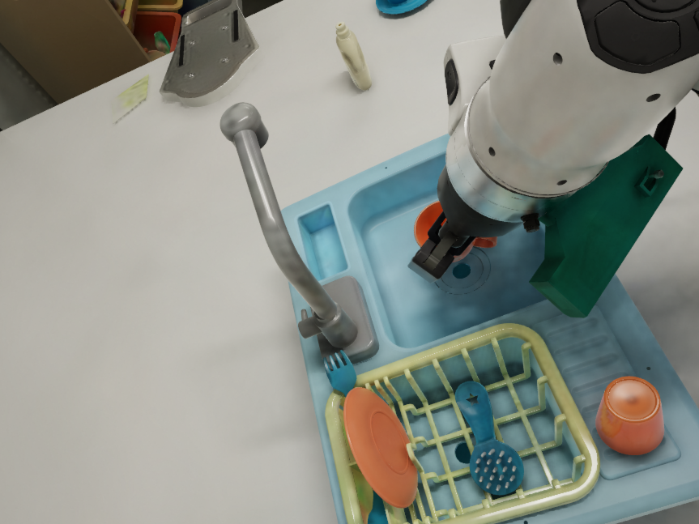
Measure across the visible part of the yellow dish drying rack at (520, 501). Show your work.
True span ≈ 14.1 cm
Edge pixels: (450, 341), (500, 521)
Span in the image = √((500 - 450)² + (521 - 341)²) = 187 px
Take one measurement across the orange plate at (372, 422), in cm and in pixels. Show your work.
True span ≈ 9.7 cm
Edge pixels: (352, 389), (410, 505)
Span in the image = √((410 - 352)² + (505 - 389)²) = 130 px
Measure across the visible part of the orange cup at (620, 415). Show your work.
True span ≈ 4.1 cm
Edge pixels: (596, 415), (663, 415)
Span in the image = 663 - 596 = 67 px
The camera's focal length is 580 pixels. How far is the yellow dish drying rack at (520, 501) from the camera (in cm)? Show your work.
Distance = focal length × true span / span in the image = 580 × 14.1 / 187 = 43.7 cm
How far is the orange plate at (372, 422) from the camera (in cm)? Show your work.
Distance = focal length × true span / span in the image = 580 × 9.7 / 130 = 43.3 cm
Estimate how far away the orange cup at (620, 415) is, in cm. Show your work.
Distance = focal length × true span / span in the image = 580 × 4.1 / 67 = 35.5 cm
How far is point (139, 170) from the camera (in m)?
0.973
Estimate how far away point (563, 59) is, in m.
0.250
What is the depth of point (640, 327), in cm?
43.1
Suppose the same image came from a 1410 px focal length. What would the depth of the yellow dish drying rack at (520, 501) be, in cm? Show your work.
Distance = focal length × true span / span in the image = 1410 × 14.1 / 187 = 106.3 cm
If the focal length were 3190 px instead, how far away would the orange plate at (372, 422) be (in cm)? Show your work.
Distance = focal length × true span / span in the image = 3190 × 9.7 / 130 = 238.0 cm
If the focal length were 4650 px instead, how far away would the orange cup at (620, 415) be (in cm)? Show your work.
Distance = focal length × true span / span in the image = 4650 × 4.1 / 67 = 284.6 cm
